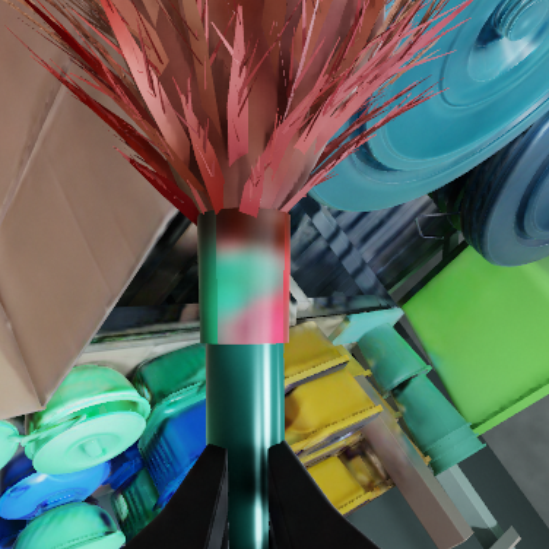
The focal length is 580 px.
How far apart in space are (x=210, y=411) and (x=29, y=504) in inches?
37.14

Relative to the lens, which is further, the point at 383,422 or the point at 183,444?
the point at 383,422

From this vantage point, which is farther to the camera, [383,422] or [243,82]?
[383,422]

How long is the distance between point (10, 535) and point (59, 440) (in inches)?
13.11

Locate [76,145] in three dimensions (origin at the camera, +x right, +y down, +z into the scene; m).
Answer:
(-0.195, -0.127, 0.566)

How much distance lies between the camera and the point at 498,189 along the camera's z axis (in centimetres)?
86.6

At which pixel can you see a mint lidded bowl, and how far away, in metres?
(81,447), 0.867 metres

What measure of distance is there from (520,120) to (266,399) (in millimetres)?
747

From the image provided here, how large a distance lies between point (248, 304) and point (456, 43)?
1.637ft

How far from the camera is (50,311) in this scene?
0.609 meters

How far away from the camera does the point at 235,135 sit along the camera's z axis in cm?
9.6

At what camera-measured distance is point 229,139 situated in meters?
0.096

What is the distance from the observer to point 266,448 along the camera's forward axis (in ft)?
0.332

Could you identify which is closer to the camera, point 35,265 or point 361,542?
point 361,542

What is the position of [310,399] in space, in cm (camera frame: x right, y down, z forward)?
(6.9, 24.4, 111.5)

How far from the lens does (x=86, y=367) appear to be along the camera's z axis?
33.66 inches

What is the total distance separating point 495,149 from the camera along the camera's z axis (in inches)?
30.91

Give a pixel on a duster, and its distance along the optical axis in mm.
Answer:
(234, 62), 88 mm

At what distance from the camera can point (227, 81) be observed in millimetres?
96
